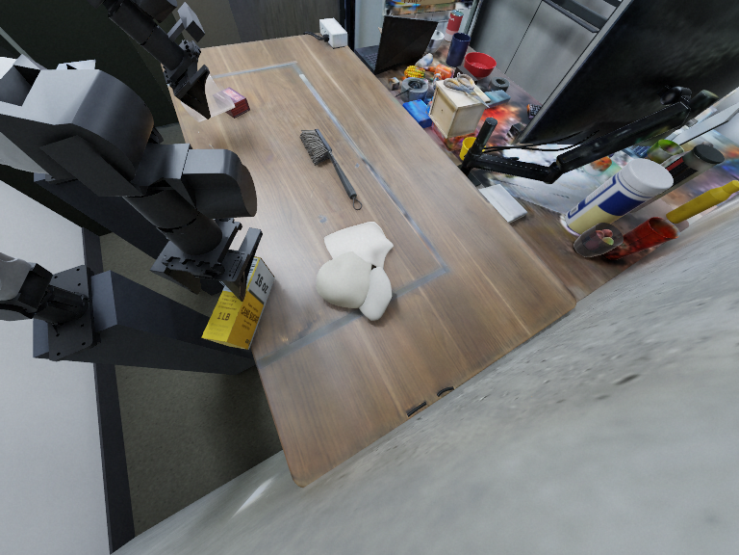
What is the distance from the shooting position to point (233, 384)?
121.3 cm

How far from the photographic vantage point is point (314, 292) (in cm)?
54.1

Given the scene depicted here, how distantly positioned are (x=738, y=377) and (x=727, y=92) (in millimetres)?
1130

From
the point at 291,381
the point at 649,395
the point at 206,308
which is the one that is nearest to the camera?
the point at 649,395

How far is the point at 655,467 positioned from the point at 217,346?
1038 millimetres

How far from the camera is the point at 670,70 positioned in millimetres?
561

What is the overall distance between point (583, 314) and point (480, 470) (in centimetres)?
48.3

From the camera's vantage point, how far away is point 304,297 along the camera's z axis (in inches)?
21.04

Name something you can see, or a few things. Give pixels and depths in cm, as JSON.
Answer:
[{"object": "red cup", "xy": [639, 237], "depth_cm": 65.0}, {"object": "black laptop", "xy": [403, 49], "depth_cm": 104.6}, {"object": "yellow bottle", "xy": [688, 212], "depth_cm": 78.6}, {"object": "canister", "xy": [612, 193], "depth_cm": 65.1}, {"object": "wooden box", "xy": [467, 116], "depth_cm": 78.9}]

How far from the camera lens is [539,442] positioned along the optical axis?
18.5 centimetres

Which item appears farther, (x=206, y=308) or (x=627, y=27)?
(x=206, y=308)

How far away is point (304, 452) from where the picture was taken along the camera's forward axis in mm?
415

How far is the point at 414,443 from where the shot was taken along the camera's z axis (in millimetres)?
320

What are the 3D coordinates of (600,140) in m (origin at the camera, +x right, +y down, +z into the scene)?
(0.638, -0.378, 0.643)

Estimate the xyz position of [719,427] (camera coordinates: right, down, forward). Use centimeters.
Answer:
(18.2, 7.8, 12.2)

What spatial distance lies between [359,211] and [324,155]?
0.22 m

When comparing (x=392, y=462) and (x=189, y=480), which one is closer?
(x=392, y=462)

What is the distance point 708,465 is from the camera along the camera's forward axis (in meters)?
0.11
